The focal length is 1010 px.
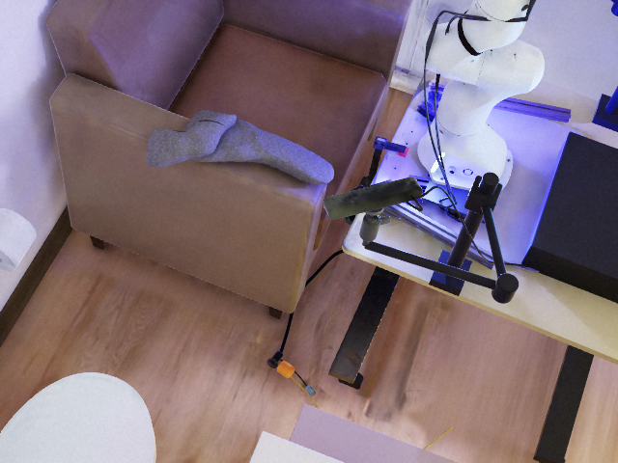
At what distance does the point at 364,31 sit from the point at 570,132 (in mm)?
711

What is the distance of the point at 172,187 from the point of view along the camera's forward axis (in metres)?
2.533

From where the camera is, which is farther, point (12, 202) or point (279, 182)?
point (12, 202)

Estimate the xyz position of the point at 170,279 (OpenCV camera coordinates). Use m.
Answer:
(-0.413, 0.142, 3.014)

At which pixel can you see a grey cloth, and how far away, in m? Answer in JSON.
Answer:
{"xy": [222, 135], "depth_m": 2.373}

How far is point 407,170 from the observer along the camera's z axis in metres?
2.373

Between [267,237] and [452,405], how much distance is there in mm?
775

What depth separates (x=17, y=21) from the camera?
2270mm

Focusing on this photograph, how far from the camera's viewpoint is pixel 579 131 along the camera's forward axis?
2.495m

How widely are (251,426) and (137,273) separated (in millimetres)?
588

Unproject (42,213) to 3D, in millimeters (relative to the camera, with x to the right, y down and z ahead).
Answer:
(-744, -50, 2819)

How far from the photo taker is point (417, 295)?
120.87 inches

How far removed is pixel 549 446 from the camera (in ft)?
8.985

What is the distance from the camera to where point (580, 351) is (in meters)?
2.907

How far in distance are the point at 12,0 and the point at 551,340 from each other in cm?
180.7

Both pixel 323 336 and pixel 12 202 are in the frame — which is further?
pixel 323 336

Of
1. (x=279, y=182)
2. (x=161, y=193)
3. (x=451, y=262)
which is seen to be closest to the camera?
(x=451, y=262)

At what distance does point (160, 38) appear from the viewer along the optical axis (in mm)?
2611
